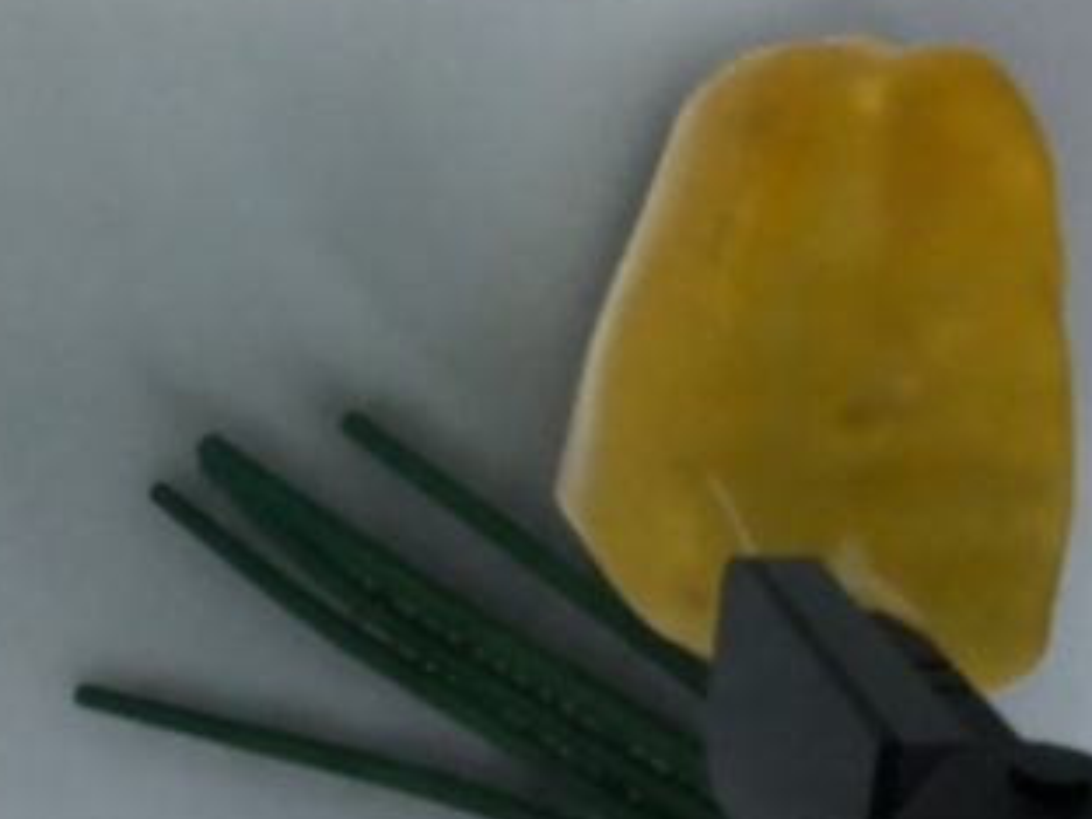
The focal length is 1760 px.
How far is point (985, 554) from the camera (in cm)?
23.4
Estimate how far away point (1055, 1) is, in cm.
27.2
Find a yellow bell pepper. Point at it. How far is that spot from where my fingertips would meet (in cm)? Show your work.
Where the fingertips would meet: at (223, 636), depth ≈ 15.8 cm
Yellow bell pepper: at (880, 236), depth ≈ 23.1 cm
Forward = object depth − fingertip depth = 23.1 − 15.8 = 7.3 cm
Right of the fingertips ≈ 8.3 cm
Down from the fingertips ≈ -4.9 cm
Distance = √(forward² + right² + down²) = √(7.3² + 8.3² + (-4.9)²) = 12.1 cm
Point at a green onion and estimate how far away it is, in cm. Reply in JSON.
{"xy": [243, 481], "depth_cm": 27.8}
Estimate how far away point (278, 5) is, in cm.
26.5
